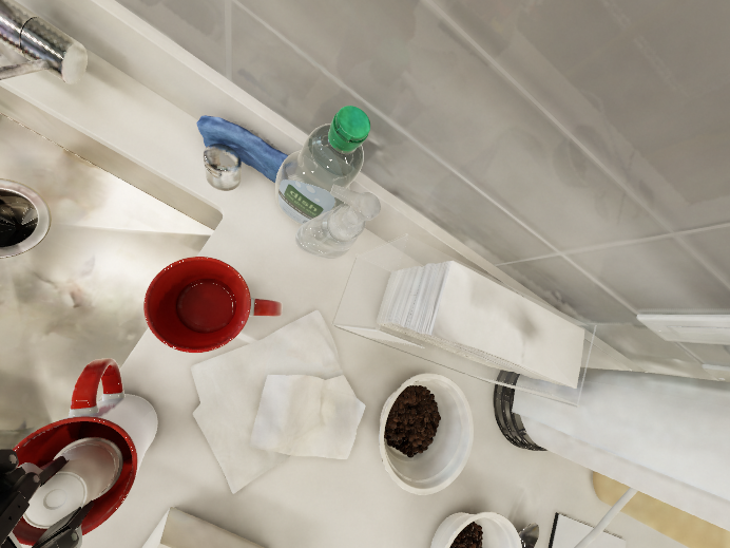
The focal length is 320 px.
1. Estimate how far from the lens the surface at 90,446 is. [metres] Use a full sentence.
From the viewpoint of this photo, the surface at 90,446 is 0.269 meters away.
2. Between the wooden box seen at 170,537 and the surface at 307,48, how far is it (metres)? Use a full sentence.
The surface at 307,48 and the wooden box seen at 170,537 sit about 0.472 meters from each other.
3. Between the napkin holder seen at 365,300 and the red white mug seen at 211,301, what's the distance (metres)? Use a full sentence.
The estimated distance from the red white mug seen at 211,301 to the napkin holder seen at 365,300 is 0.192 meters.
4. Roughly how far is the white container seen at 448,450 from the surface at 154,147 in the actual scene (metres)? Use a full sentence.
The 3D distance between the white container seen at 448,450 and the surface at 154,147 comes to 0.572 meters.
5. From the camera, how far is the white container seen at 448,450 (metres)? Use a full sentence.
Seen from the camera, the white container seen at 448,450 lies at a depth of 0.471 meters.
